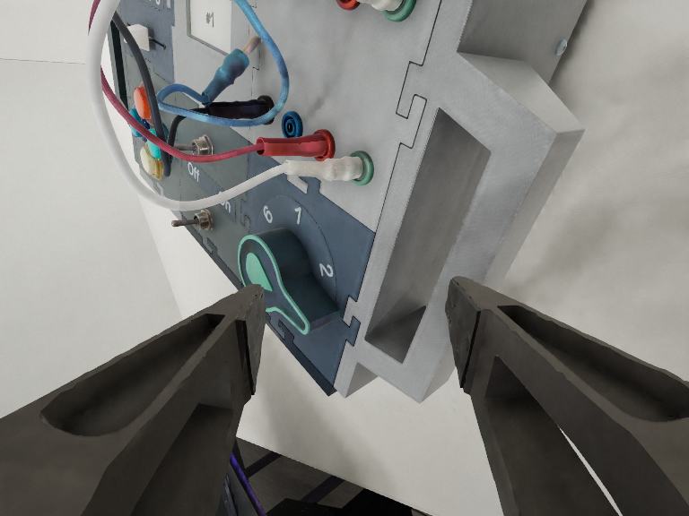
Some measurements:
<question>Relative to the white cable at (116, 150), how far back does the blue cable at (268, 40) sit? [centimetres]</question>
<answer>3.4</answer>
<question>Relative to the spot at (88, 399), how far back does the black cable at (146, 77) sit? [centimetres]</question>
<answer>6.1</answer>
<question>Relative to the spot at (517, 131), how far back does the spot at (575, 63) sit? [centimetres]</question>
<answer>5.9</answer>
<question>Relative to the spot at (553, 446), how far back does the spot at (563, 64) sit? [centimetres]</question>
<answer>9.0</answer>
